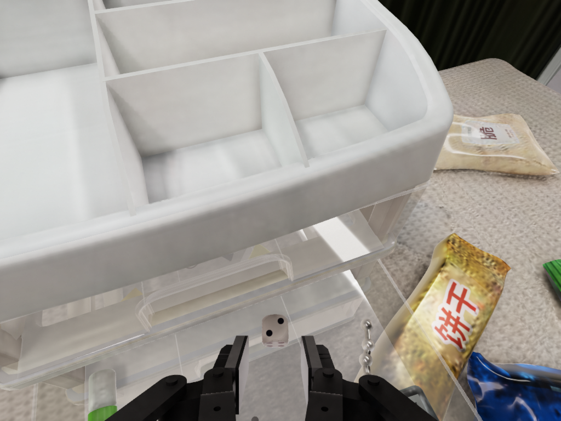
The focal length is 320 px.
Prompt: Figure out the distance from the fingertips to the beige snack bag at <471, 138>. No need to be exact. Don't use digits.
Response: Thirty-eight centimetres.

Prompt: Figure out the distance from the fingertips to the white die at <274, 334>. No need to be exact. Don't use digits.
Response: Two centimetres.

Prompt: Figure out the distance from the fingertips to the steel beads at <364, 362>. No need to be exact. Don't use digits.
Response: Six centimetres.

